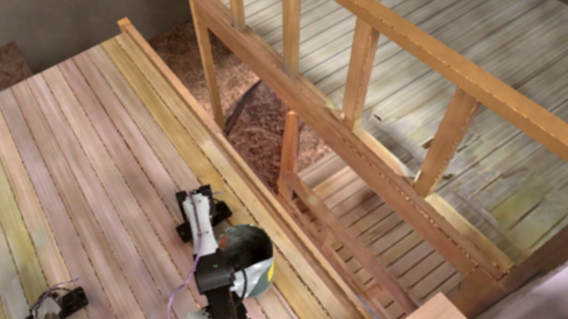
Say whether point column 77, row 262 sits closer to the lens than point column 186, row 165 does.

yep

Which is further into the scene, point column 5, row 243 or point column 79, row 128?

point column 79, row 128

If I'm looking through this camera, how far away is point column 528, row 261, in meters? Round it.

roughly 1.3 m

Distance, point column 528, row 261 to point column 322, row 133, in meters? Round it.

roughly 0.9 m

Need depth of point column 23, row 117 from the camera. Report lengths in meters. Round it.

roughly 1.8 m

